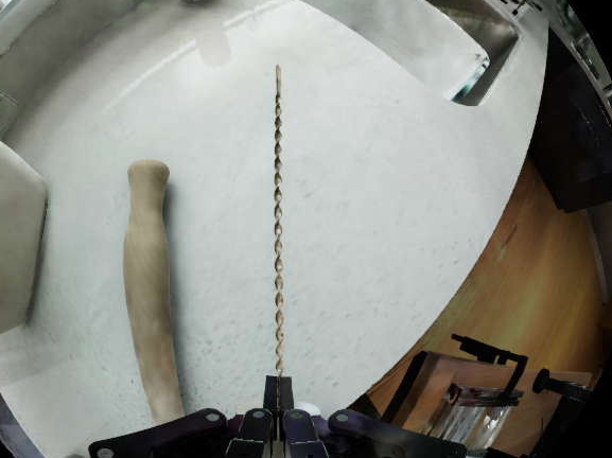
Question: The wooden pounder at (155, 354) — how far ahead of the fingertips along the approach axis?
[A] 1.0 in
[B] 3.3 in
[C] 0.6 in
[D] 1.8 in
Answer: [A] 1.0 in

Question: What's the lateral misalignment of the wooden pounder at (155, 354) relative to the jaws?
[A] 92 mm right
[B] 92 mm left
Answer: [B] 92 mm left

